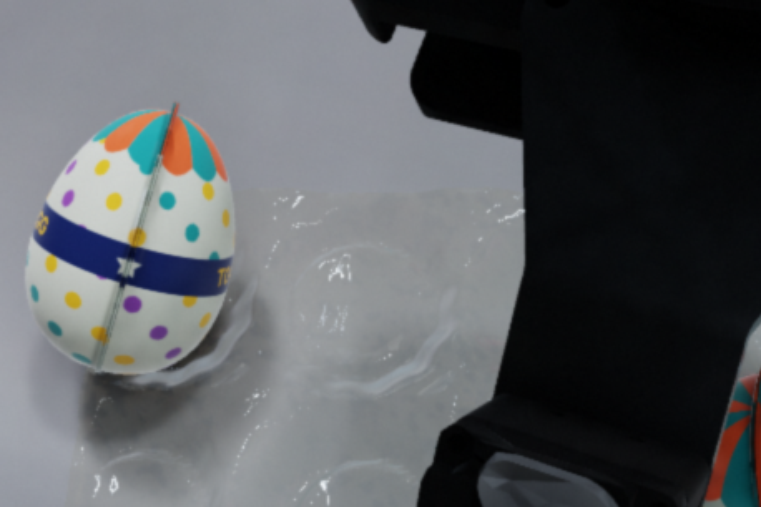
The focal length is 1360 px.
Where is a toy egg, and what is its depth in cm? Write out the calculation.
Position in the image: (152, 198)
Edge pixels: (129, 113), (129, 373)
Apparent size = 373 - 113 = 260 px
Physical size ≈ 6.2 cm
Distance from the camera = focal length * physical size / apparent size = 1360 * 6.2 / 260 = 32.4 cm
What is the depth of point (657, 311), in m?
0.147
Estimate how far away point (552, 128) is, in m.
0.157
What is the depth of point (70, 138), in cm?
40.2
